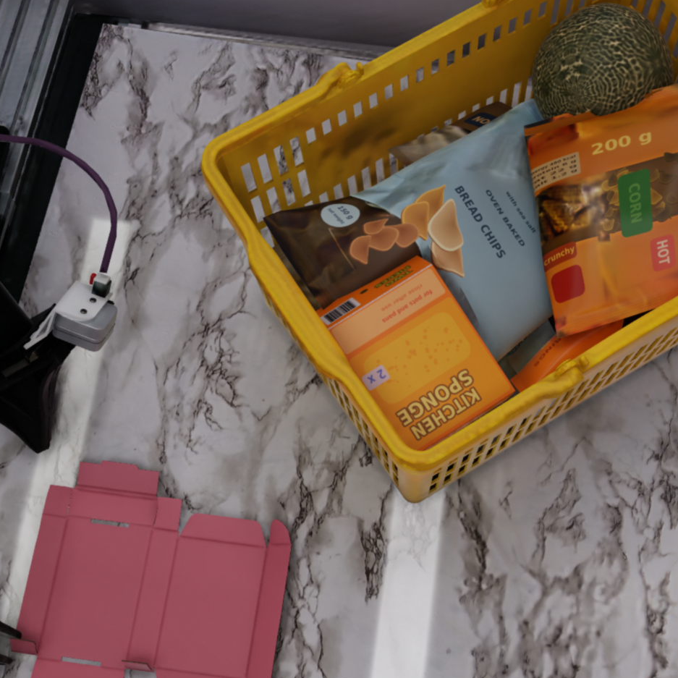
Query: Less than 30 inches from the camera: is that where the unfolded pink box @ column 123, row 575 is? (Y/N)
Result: N
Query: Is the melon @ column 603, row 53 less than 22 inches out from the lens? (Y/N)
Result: N
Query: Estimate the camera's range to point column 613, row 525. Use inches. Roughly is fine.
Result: approximately 48 inches
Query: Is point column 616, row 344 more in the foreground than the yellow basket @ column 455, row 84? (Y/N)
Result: Y
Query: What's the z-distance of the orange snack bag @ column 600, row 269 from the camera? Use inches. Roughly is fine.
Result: approximately 44 inches
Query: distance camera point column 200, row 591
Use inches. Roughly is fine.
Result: approximately 47 inches
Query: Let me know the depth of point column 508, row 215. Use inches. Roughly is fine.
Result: approximately 45 inches
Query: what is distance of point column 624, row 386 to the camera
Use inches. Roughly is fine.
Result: approximately 50 inches
